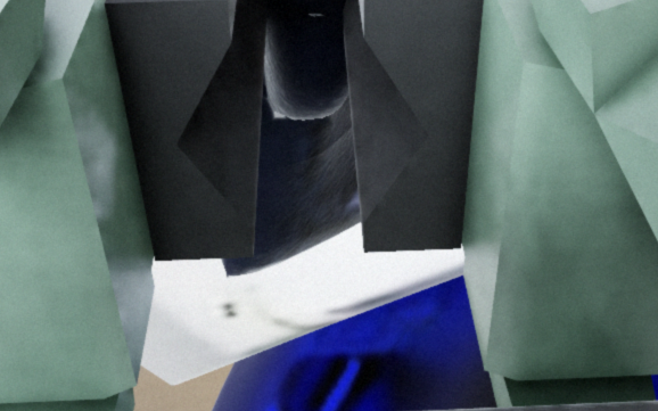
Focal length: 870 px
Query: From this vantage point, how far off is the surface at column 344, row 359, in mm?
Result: 1148 millimeters.
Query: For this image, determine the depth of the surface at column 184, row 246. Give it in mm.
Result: 66 millimeters.
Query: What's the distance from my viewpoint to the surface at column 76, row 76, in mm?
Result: 47 millimeters.
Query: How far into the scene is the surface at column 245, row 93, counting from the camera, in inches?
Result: 3.0 inches.
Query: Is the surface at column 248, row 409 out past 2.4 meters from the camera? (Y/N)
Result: N.
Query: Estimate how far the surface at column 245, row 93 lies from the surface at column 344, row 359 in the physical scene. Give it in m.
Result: 1.091 meters.
